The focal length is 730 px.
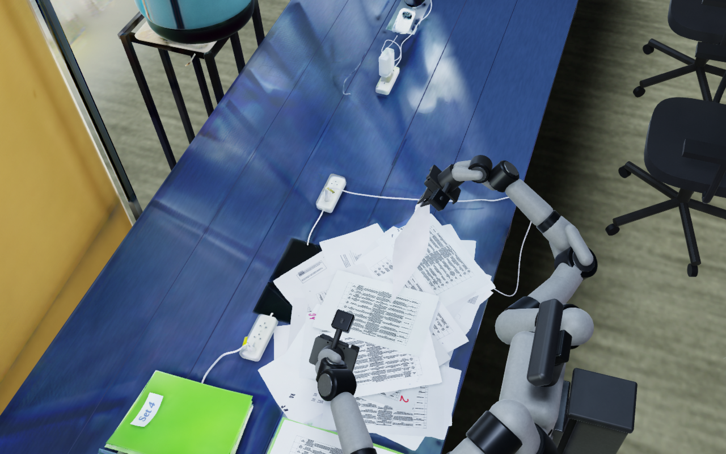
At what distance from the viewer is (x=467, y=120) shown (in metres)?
2.690

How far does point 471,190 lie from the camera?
247.9cm

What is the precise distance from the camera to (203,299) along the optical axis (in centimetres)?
225.0

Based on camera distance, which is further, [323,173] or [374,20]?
[374,20]

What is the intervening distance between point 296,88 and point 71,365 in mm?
1316

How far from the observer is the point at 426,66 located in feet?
9.491

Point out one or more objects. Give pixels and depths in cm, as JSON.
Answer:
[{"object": "flat black rectangle", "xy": [288, 259], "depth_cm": 232.9}]

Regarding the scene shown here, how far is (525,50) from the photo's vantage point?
2.924 meters

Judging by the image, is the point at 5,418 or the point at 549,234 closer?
the point at 549,234

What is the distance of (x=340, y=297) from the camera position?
2222 mm

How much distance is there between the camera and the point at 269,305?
222.4 centimetres

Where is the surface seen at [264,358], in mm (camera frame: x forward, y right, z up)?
(2115, -285, -379)

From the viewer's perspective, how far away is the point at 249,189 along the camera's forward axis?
2.525 m

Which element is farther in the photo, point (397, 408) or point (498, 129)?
point (498, 129)

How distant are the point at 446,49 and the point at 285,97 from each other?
68.6 centimetres

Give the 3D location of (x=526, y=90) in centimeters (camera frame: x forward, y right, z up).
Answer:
(277.8, 61.8, 51.7)

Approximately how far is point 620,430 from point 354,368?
821 millimetres

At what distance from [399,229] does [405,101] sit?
0.619 metres
